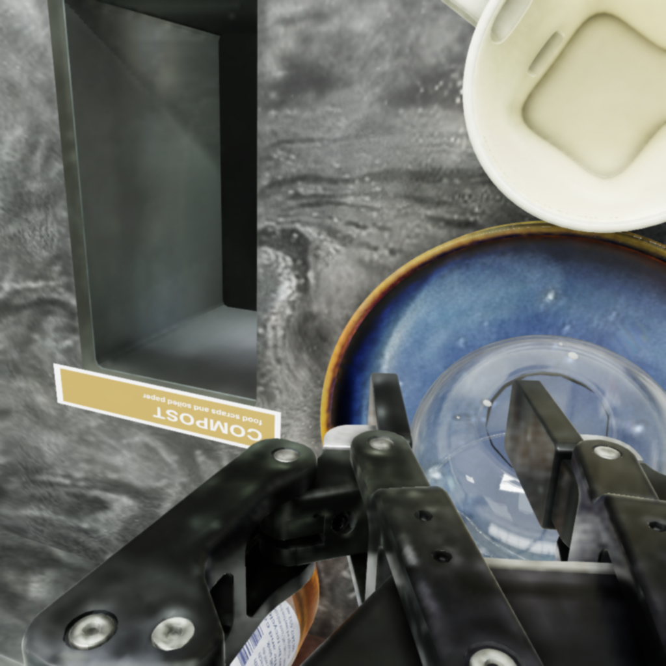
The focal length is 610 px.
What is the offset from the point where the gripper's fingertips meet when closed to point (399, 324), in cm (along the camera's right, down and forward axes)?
(0.2, -2.6, 14.6)

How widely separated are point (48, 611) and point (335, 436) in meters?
0.068

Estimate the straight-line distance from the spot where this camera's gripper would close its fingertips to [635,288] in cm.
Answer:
15.0

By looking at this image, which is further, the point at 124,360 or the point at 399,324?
the point at 124,360

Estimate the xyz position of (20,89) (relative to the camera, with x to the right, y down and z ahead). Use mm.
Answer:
(-203, -158, 396)

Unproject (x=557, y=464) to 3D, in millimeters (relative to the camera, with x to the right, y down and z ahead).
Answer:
(48, 28, 129)

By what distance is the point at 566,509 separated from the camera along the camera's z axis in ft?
0.409

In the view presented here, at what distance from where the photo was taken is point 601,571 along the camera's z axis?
0.092 metres

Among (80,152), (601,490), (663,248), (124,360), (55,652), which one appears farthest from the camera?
(124,360)

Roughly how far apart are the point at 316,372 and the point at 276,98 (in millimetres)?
161

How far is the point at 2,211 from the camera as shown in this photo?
1.416ft

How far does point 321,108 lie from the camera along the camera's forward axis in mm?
329

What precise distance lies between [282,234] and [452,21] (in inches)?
5.63

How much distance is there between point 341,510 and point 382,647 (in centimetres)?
4.0

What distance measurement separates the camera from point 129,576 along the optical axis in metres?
0.083

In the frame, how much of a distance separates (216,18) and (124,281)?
212 mm

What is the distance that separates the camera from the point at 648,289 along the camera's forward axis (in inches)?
10.51

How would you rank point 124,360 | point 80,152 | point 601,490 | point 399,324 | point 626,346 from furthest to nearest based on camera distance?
point 124,360, point 80,152, point 399,324, point 626,346, point 601,490

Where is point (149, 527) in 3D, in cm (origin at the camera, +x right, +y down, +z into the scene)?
(-2.8, 3.0, 9.3)

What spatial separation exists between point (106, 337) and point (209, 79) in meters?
0.249

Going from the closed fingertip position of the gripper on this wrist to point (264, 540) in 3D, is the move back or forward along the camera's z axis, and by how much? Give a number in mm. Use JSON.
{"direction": "back", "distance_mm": 49}

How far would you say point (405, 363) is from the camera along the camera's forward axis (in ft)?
1.055

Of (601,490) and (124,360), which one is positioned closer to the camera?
(601,490)

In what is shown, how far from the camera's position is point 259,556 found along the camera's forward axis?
0.121 m

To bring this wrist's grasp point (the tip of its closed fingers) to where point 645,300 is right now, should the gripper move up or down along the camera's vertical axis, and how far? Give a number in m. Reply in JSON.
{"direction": "up", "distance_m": 0.036}

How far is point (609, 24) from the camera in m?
0.266

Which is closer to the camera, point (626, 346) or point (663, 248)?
point (663, 248)
